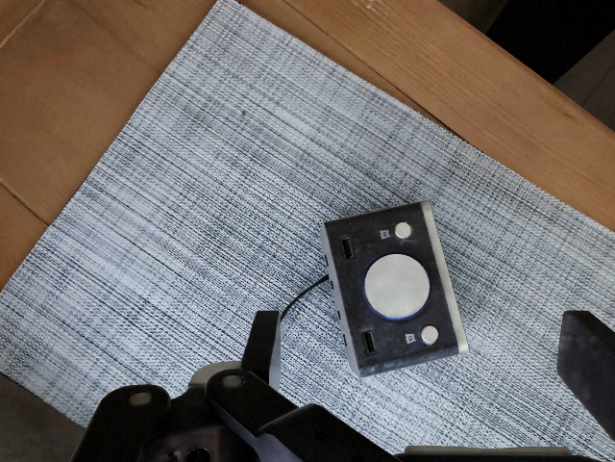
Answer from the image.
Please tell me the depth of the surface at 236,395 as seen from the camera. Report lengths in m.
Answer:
That's 0.104m.
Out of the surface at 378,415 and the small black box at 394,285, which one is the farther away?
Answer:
The surface at 378,415, by depth.
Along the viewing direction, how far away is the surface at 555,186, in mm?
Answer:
Looks like 389mm.
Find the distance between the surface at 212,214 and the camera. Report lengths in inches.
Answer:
Estimated at 15.1in.
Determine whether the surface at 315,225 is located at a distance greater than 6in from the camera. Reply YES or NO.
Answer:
YES
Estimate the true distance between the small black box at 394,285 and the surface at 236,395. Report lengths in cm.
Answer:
Close to 21.3cm.
